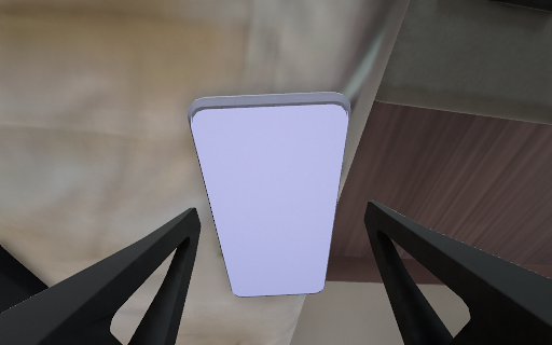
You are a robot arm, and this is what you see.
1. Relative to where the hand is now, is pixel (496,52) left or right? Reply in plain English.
In the photo, pixel (496,52) is found to the right of the gripper.
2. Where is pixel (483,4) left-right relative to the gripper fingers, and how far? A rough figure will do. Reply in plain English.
The lateral shift required before the jaws line up with pixel (483,4) is 10 inches right.
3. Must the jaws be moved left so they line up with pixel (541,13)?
No
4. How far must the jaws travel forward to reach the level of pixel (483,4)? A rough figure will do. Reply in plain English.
The fingertips would draw even with pixel (483,4) after a forward move of 9 inches.
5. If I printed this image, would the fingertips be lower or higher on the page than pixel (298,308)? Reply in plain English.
The fingertips are higher in the image.
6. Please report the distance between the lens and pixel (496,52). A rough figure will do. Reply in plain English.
The z-distance from the camera to pixel (496,52) is 11 inches.
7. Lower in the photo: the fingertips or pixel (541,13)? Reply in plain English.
In the photo, the fingertips appear lower than pixel (541,13).
